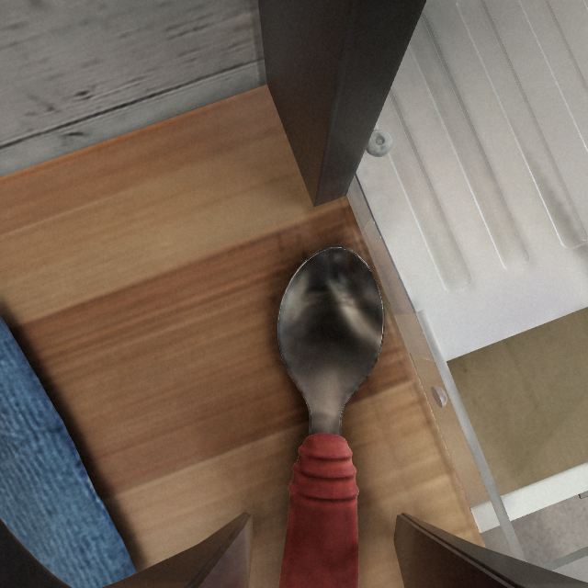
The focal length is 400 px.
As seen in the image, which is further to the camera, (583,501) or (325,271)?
(583,501)

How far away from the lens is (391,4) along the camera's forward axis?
0.051 metres

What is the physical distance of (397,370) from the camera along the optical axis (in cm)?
12.6

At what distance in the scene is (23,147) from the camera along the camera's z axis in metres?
0.121

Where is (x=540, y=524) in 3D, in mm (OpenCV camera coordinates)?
(377, 352, 617)

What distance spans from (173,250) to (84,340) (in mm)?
40

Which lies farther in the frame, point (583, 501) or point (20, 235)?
point (583, 501)

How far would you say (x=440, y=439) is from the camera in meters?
0.125

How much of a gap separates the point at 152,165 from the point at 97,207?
22 mm

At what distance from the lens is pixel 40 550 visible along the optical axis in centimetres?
11.4

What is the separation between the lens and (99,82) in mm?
107

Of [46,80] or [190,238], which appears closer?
[46,80]

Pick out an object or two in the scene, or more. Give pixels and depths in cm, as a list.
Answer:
- spoon (313, 344): 12.4 cm

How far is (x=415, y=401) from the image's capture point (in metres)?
0.126

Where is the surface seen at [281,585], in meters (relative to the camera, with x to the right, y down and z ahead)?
(-0.003, 0.078, 0.107)

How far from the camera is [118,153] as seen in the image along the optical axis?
0.132 m

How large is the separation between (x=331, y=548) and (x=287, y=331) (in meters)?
0.059

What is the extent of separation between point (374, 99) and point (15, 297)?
122 millimetres
